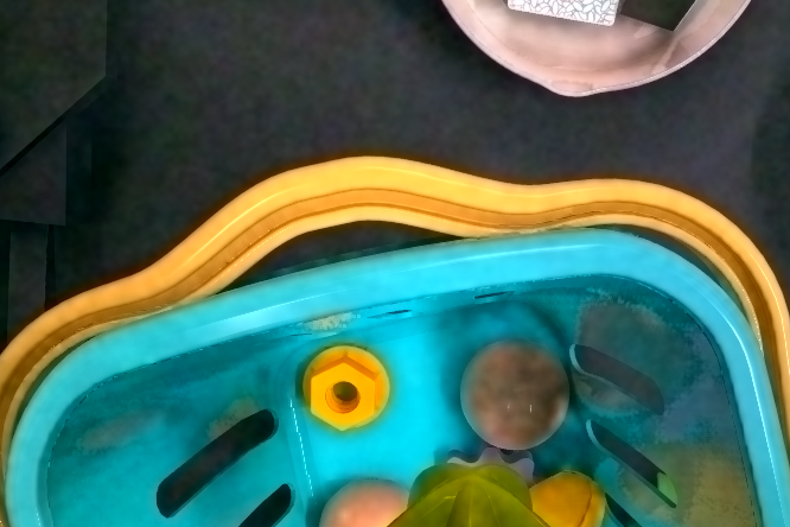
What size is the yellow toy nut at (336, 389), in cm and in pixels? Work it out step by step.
Real size ≈ 3.4 cm
Edge pixels: (306, 400), (386, 373)
Size in pixels = sqrt((386 - 306)^2 + (400 - 373)^2) = 84 px
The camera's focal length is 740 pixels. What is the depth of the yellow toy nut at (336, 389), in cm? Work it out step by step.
Distance = focal length * real size / size in pixels = 740 * 3.4 / 84 = 30.0 cm
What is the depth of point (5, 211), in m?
0.253
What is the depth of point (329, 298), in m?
0.160
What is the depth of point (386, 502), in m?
0.288
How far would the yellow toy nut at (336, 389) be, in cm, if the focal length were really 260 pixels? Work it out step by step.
Distance = focal length * real size / size in pixels = 260 * 3.4 / 84 = 10.5 cm
